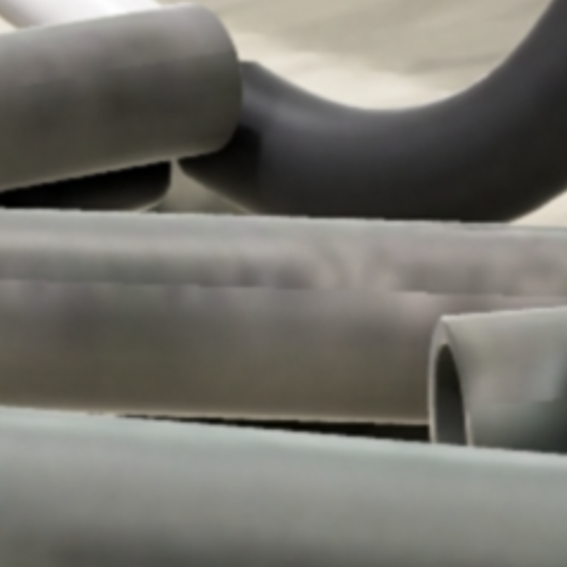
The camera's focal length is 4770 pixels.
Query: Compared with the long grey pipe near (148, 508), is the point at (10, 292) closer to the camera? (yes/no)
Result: No.
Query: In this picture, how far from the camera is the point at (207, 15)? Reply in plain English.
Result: Relative to the camera, the point at (207, 15) sits at a depth of 0.657 metres.
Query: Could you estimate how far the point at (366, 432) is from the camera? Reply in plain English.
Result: The image puts the point at (366, 432) at a depth of 0.590 metres.
